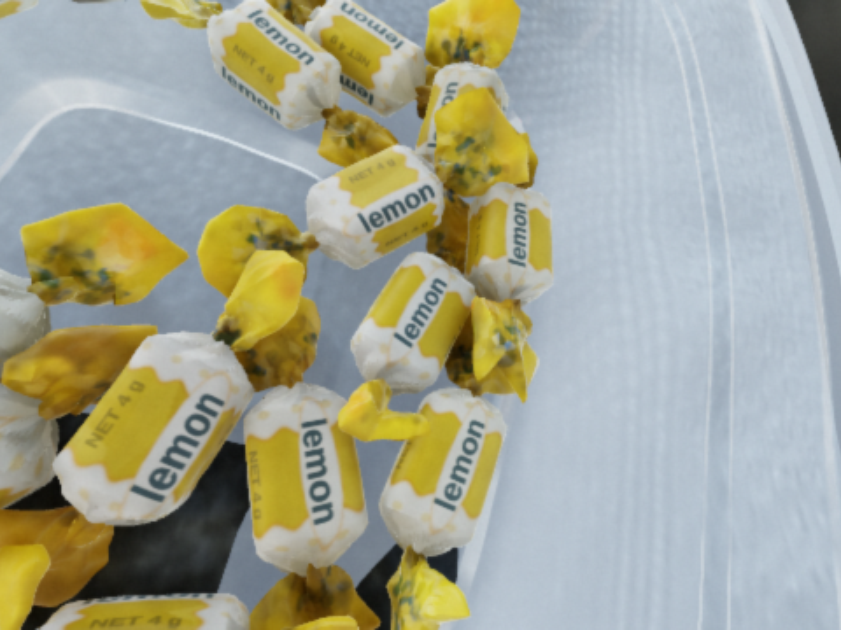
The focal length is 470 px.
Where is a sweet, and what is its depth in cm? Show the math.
Location: (430, 314)
Edges: (370, 309), (457, 337)
Size in the image = √((457 − 370)² + (337 − 309)²) = 91 px
Physical size ≈ 1.5 cm
Distance from the camera = focal length × physical size ÷ size in the image = 470 × 1.5 ÷ 91 = 7.7 cm
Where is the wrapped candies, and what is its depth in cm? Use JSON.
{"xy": [2, 611], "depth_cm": 5.1}
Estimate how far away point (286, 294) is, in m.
0.069
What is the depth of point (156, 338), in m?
0.063
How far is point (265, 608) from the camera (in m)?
0.062
